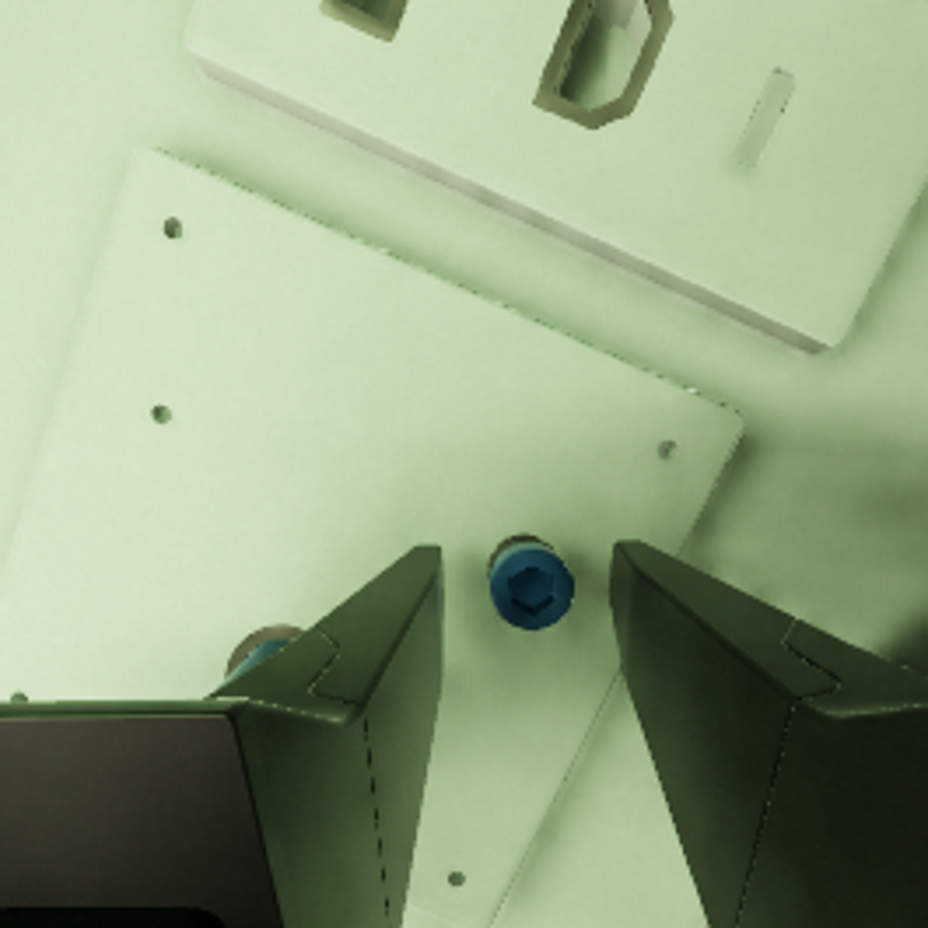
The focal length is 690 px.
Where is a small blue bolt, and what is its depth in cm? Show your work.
Location: (516, 586)
Edges: (532, 543), (532, 629)
Size in pixels = 629 − 543 = 86 px
Real size ≈ 1.3 cm
Depth = focal length × real size ÷ size in pixels = 690 × 1.3 ÷ 86 = 10.4 cm
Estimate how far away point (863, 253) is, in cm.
11.1
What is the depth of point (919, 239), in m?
0.118
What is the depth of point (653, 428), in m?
0.117
